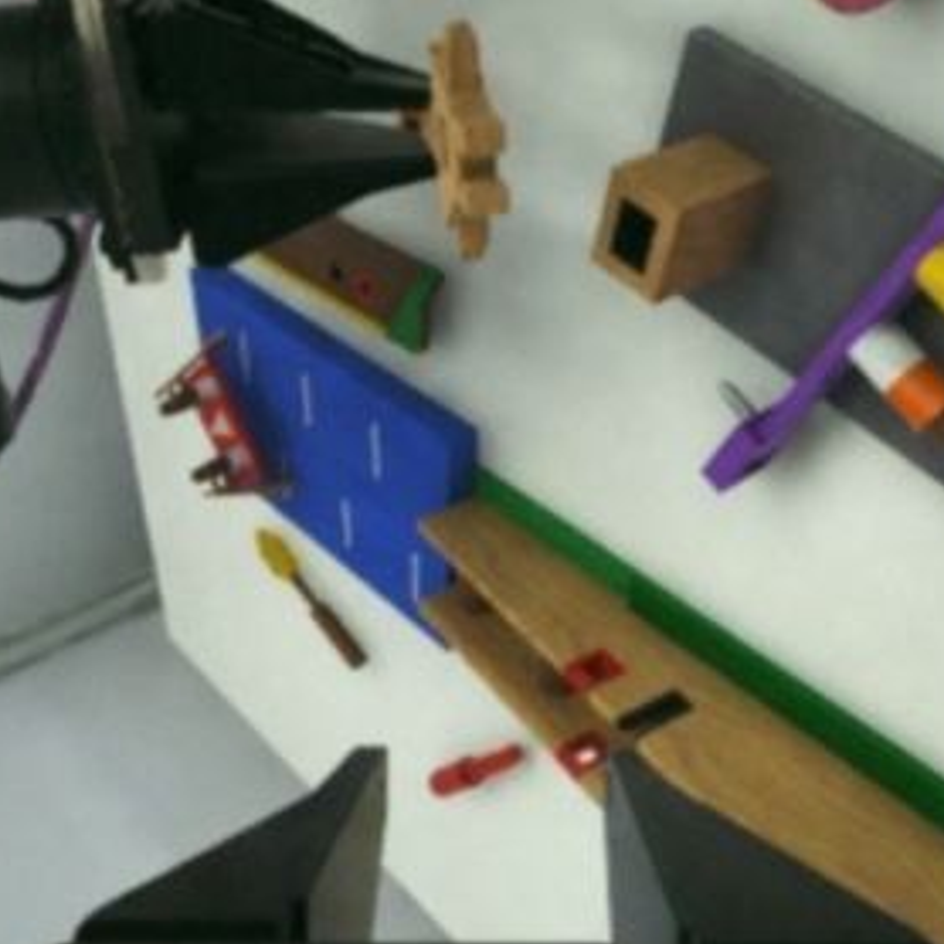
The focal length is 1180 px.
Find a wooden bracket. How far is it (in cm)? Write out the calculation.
Pixel: (466, 185)
Endpoints: (441, 40), (488, 231)
Apparent size = sqrt((488 - 441)**2 + (231 - 40)**2) = 197 px
Real size ~ 4.5 cm
Depth = focal length * real size / apparent size = 1180 * 4.5 / 197 = 27.0 cm
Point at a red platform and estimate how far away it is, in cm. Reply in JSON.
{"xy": [236, 460], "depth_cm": 60.0}
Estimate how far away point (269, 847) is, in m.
0.143
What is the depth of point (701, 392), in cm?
40.2
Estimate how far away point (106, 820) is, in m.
0.853
